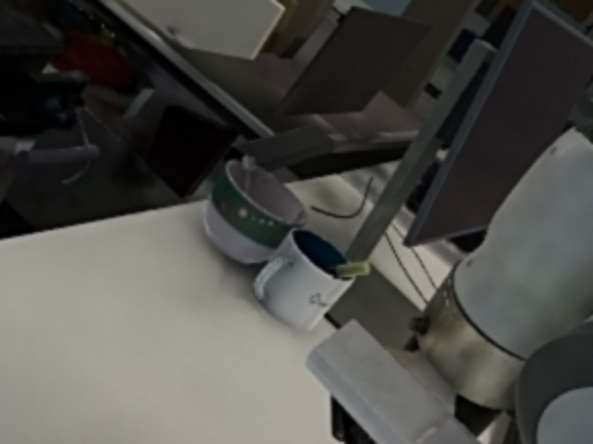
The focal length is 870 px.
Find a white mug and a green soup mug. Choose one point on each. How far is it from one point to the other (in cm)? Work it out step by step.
White mug: pixel (300, 304), depth ≈ 110.4 cm
Green soup mug: pixel (245, 216), depth ≈ 113.1 cm
Offset across the image ≈ 13.2 cm
Depth offset = 113.1 - 110.4 = 2.7 cm
Straight-line distance = √(offset across the image² + depth offset²) = √(13.2² + 2.7²) = 13.5 cm
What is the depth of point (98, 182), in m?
2.493
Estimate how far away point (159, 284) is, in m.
1.023
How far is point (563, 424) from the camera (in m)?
0.388
